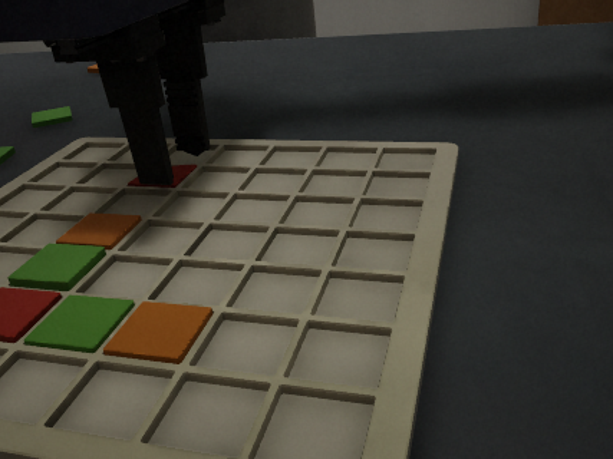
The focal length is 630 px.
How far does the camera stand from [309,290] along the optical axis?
0.224m

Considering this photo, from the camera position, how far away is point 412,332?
19.3 cm

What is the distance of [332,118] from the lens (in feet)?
1.307

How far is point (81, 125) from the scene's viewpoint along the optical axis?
1.421ft

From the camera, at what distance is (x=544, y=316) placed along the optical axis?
0.671 feet

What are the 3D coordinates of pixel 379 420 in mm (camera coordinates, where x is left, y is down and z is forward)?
(-19, 49, 162)

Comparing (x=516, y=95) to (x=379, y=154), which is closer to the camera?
(x=379, y=154)

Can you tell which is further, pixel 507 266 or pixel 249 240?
pixel 249 240

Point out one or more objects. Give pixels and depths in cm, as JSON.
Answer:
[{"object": "orange square tile", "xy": [117, 225], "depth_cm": 27.2}, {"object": "red rounded tile", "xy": [23, 309], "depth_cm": 22.1}]

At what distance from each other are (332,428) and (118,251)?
0.129 m

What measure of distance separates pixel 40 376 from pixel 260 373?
0.069 meters

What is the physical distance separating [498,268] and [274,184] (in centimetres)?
12.1

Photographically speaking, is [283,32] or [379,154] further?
[283,32]

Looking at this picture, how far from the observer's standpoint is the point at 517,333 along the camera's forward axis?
19.8cm

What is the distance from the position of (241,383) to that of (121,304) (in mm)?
61

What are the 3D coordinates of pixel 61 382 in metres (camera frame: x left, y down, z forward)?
(0.074, 0.046, 0.193)

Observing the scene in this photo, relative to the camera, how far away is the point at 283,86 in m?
0.473

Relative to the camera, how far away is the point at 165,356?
0.191 m
